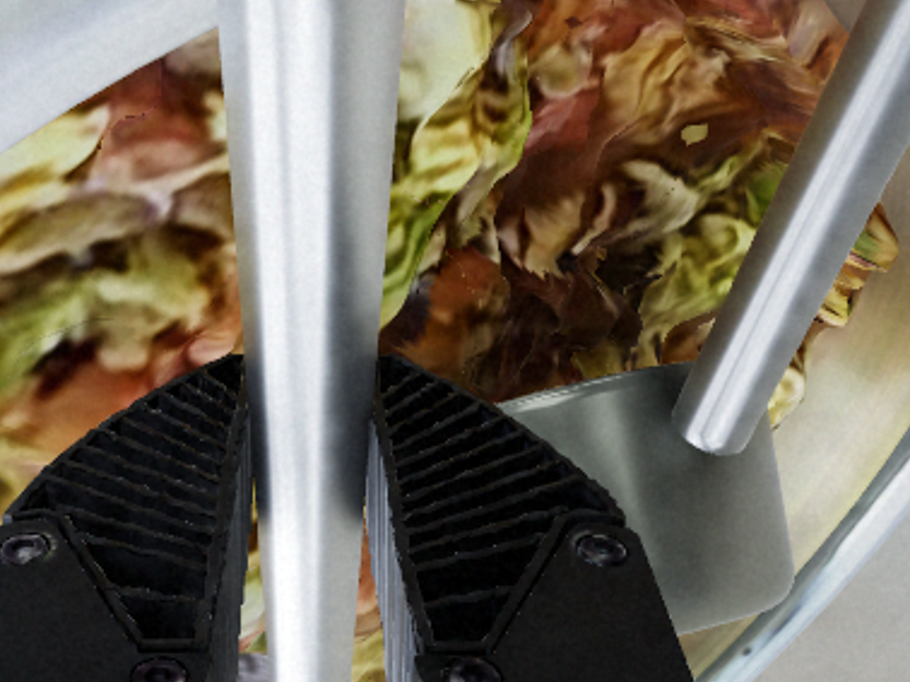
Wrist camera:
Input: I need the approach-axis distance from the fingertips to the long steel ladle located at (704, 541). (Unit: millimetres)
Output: 88 millimetres
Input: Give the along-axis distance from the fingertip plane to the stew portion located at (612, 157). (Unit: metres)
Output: 0.189 metres
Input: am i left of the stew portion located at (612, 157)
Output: Yes
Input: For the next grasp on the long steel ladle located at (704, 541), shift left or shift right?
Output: Right
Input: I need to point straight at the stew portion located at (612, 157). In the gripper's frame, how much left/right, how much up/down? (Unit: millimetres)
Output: 99 millimetres to the right and 12 millimetres down
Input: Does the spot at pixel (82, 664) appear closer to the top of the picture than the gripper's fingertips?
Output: No
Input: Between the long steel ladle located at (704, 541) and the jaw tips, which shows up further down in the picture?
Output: The long steel ladle located at (704, 541)
